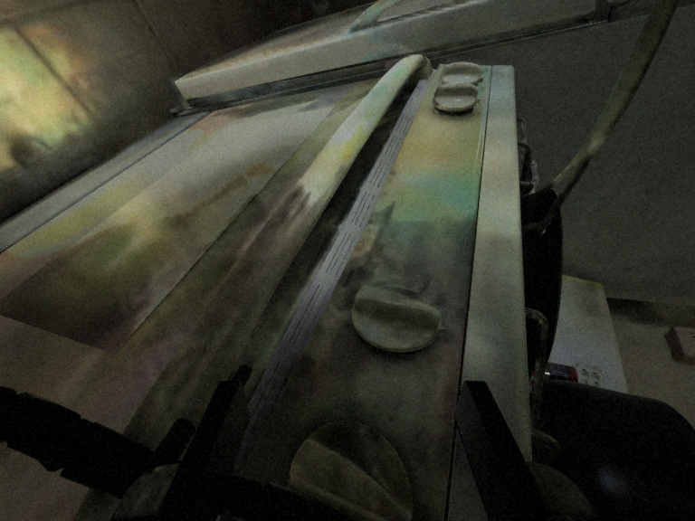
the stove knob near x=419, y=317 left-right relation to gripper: right
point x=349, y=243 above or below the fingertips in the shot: above
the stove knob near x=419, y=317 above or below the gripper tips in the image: above
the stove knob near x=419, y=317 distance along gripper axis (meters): 0.051
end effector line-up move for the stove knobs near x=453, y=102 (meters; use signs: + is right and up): 0.137, 0.096
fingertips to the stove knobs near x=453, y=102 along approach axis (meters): 0.351
